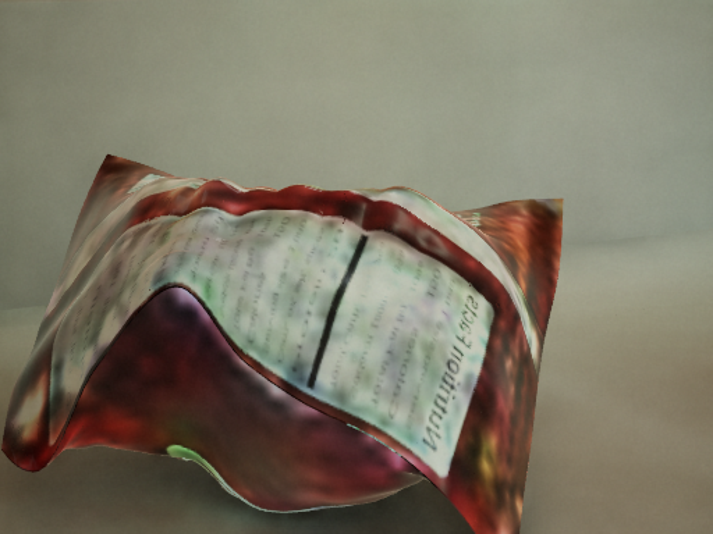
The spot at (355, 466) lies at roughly 10.9 inches from the camera.
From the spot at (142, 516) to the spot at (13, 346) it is 5.5 inches.
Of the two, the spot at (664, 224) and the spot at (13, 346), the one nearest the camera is the spot at (13, 346).
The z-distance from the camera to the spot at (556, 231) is 14.4 inches.
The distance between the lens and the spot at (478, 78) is 21.0 inches.
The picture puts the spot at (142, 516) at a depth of 11.8 inches.
